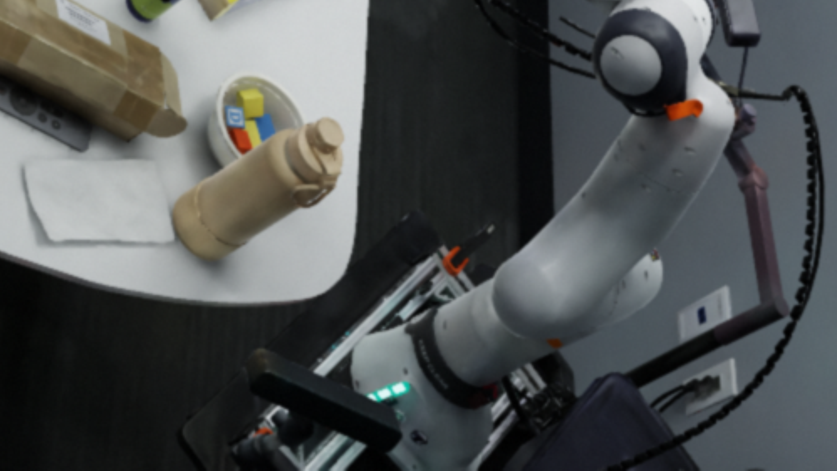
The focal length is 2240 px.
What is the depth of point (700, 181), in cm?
251.2
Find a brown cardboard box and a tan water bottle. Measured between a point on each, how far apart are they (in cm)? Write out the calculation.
Brown cardboard box: pixel (24, 20), depth ≈ 264.9 cm
Tan water bottle: pixel (208, 228), depth ≈ 272.7 cm
Offset across the image ≈ 33.1 cm
Depth offset = 272.7 - 264.9 = 7.8 cm
Distance = sqrt(offset across the image^2 + depth offset^2) = sqrt(33.1^2 + 7.8^2) = 34.0 cm
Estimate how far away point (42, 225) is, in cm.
262.3
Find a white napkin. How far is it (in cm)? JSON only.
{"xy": [93, 186], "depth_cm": 270.1}
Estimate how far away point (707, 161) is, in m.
2.494
